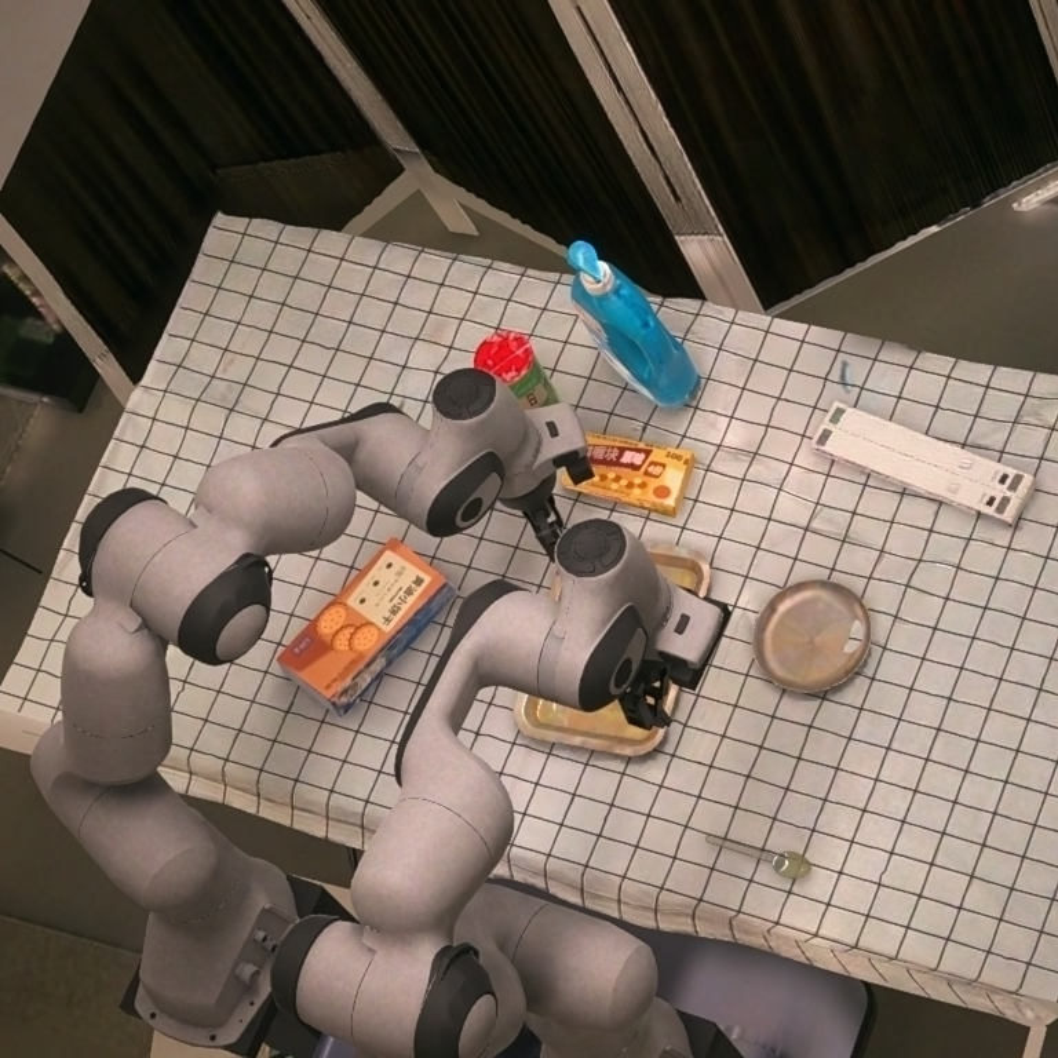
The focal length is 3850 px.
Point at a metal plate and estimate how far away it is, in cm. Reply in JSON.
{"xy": [805, 661], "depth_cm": 431.5}
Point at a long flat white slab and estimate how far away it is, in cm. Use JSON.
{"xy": [929, 455], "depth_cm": 436.8}
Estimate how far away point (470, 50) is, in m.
4.667
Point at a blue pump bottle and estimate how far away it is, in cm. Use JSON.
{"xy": [655, 362], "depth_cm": 437.8}
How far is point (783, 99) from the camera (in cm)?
474.2
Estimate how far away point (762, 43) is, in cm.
462.8
